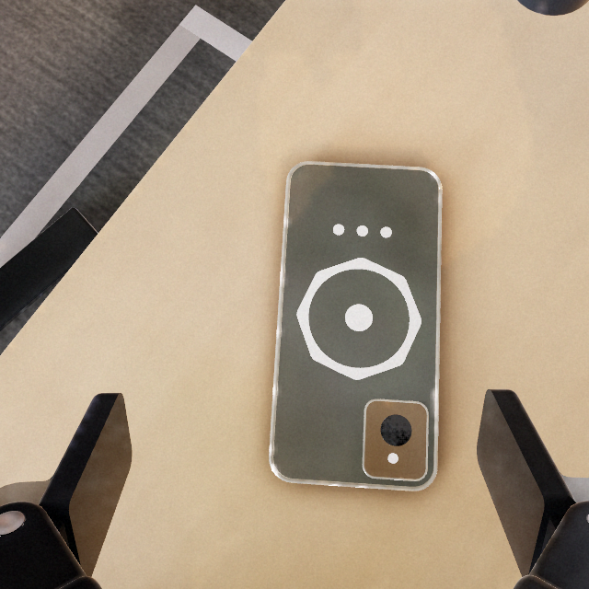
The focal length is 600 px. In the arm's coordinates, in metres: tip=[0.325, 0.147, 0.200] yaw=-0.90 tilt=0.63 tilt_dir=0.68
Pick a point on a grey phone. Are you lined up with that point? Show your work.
Grey phone: pixel (356, 222)
Spot straight below the gripper: (301, 396)
Error right in the picture ≈ 0.026 m
Error up in the picture ≈ 0.080 m
Picture right, in the arm's axes = (cos(yaw), sin(yaw)) = (cos(-0.90), sin(-0.90)) = (0.622, -0.783)
Picture up, in the arm's axes = (-sin(yaw), cos(yaw)) = (0.783, 0.622)
Move = error right × picture right + error up × picture up = 0.026 × (0.622, -0.783) + 0.080 × (0.783, 0.622) = (0.079, 0.029) m
New position = tip + move = (0.325, 0.147) + (0.079, 0.029) = (0.404, 0.176) m
Length of the move = √(0.079² + 0.029²) = 0.084 m
Lined up (within 0.02 m)? 0.084 ≥ 0.02, so no
